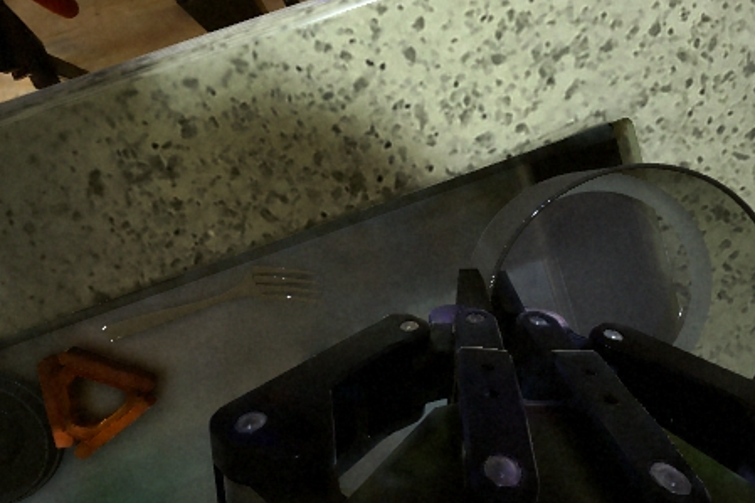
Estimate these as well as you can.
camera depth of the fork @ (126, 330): 34.7 cm
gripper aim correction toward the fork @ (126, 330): 23.9 cm to the left; 10.1 cm down
